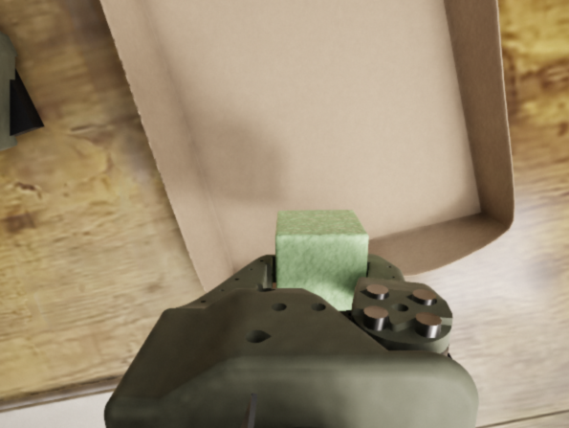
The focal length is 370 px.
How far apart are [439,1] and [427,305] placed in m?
0.171

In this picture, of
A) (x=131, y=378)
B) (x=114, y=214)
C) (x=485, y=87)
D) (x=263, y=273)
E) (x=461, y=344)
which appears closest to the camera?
(x=131, y=378)

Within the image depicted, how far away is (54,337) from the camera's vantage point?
0.245 metres

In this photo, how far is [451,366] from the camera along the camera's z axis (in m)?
0.061

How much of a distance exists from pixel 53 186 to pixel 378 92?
18.9 centimetres

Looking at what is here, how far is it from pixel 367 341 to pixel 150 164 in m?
0.180

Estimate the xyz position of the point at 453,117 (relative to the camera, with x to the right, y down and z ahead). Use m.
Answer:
(0.091, -0.052, 0.201)

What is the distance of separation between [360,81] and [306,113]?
0.032m

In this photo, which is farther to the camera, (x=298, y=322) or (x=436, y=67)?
(x=436, y=67)

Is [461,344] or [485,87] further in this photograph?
[461,344]

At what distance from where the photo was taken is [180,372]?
6.8 cm

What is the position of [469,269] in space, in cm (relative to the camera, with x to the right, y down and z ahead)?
(11.4, 3.4, 22.9)

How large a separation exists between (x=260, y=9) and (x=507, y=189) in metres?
0.154

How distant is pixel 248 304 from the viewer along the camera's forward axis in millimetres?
78

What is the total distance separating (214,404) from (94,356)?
0.749 ft

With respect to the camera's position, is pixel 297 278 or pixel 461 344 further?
pixel 461 344

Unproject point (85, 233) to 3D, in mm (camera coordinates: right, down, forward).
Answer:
(-118, 11, 225)

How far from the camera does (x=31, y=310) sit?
24.0 cm

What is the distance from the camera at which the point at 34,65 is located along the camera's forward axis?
7.82 inches

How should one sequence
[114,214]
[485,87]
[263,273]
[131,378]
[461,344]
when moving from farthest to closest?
[461,344]
[114,214]
[485,87]
[263,273]
[131,378]

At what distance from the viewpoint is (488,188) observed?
0.203m

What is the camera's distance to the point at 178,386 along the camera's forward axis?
2.51 inches

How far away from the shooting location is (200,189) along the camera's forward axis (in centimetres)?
21.0
